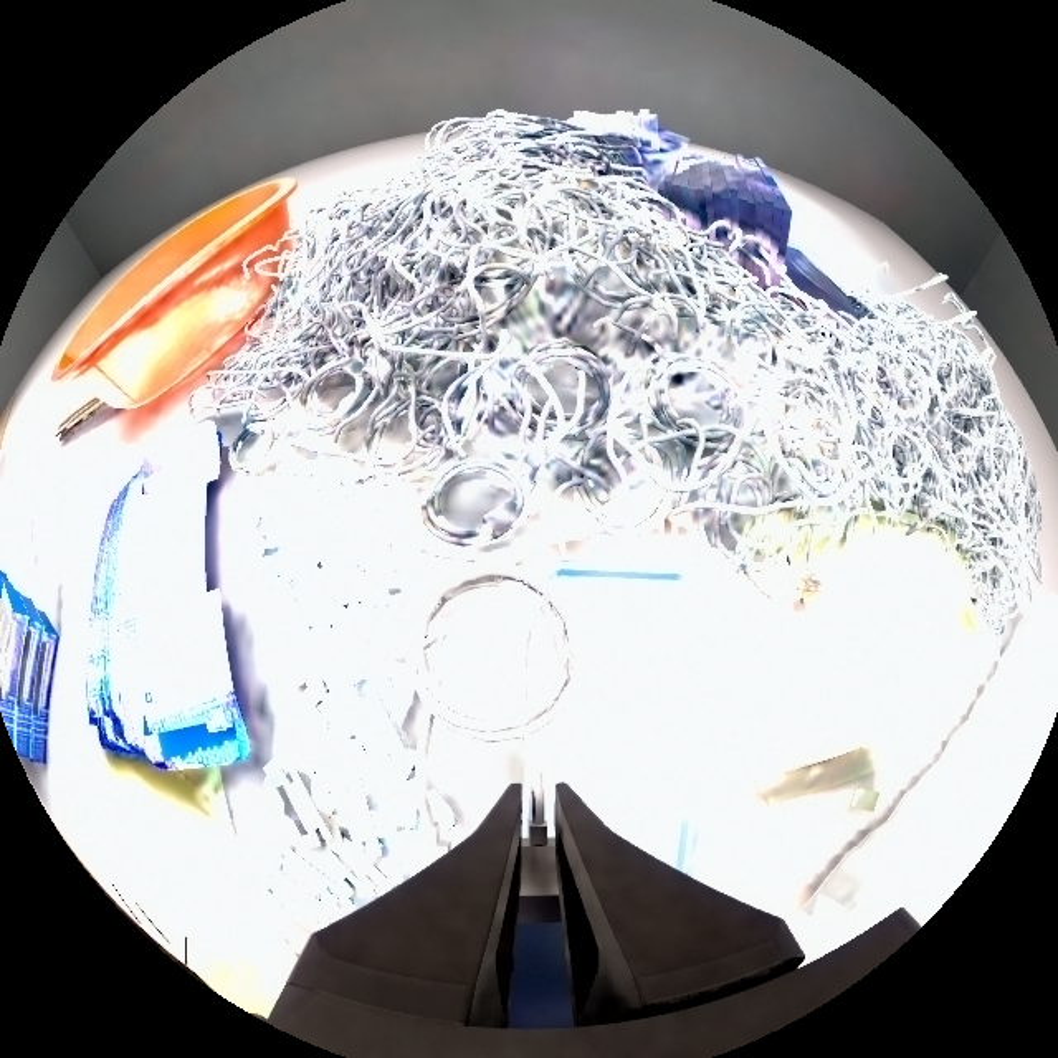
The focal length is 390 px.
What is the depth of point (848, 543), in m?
0.171
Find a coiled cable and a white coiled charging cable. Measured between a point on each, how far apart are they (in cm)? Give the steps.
Coiled cable: pixel (519, 514), depth ≈ 18.0 cm
White coiled charging cable: pixel (564, 665), depth ≈ 10.2 cm
Gap in the image plane ≈ 4.6 cm
Depth gap = 18.0 - 10.2 = 7.8 cm
Straight-line distance = √(gap in the image plane² + depth gap²) = √(4.6² + 7.8²) = 9.1 cm
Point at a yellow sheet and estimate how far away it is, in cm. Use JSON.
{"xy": [857, 630], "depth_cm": 15.7}
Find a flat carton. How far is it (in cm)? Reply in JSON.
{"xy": [181, 680], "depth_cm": 13.0}
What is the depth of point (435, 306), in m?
0.184
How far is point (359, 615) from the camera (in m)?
0.162
